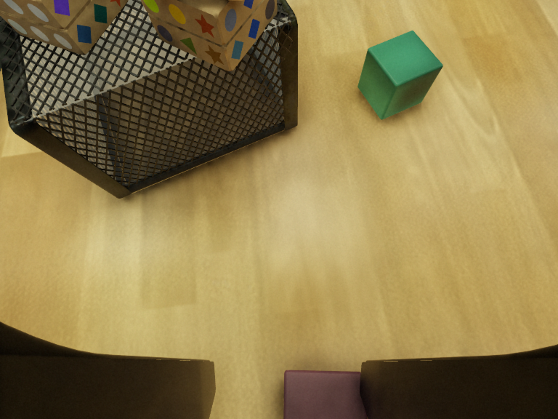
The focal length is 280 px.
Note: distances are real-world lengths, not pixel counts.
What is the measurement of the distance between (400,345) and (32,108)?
159 millimetres

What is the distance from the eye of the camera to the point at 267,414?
0.371 ft

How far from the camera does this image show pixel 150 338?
0.408 ft

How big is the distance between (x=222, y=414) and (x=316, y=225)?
8.7 centimetres

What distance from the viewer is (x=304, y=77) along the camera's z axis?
0.543 feet

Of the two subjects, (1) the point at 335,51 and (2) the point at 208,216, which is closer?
(2) the point at 208,216

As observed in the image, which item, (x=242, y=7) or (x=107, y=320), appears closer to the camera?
(x=242, y=7)

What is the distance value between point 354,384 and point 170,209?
0.11 metres

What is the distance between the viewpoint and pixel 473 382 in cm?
4.0

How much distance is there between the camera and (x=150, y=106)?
0.10 m

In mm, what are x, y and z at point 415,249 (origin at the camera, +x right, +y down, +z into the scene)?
(63, 19, 130)

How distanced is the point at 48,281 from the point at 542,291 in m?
0.22

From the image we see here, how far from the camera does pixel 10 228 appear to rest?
0.14 metres

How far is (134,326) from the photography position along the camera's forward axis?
0.13m

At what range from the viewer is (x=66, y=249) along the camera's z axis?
0.14 m

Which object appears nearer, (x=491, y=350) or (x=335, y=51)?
(x=491, y=350)

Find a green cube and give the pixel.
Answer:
[402, 69]

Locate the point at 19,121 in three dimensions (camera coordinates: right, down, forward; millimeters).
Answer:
(-83, -28, 90)
